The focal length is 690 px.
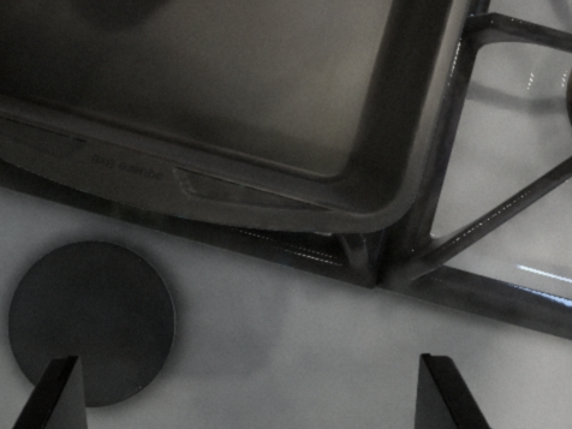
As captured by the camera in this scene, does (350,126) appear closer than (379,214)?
No

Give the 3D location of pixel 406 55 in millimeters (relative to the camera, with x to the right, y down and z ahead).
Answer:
(50, -66, 293)

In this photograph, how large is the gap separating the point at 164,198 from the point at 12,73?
104 millimetres

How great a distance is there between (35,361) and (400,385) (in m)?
0.177

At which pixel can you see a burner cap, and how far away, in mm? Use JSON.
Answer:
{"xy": [49, 303], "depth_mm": 326}

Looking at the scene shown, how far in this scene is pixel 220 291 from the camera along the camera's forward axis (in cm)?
33.9

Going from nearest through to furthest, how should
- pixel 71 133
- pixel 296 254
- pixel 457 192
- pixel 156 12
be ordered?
pixel 71 133 → pixel 156 12 → pixel 296 254 → pixel 457 192

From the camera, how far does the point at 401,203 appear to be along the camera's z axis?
26.7 centimetres

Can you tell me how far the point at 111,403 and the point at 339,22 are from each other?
20.8 centimetres

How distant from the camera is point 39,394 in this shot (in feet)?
0.451

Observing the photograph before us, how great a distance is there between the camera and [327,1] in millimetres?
315

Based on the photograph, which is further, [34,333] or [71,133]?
[34,333]

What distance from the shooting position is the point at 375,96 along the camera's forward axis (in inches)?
12.26

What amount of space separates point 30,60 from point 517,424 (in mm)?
289

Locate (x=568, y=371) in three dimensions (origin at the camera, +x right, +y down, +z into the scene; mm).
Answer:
(139, 78, 349)

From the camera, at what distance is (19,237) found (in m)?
0.334

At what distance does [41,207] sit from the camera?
33.5 cm

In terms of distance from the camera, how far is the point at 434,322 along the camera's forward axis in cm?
34.6
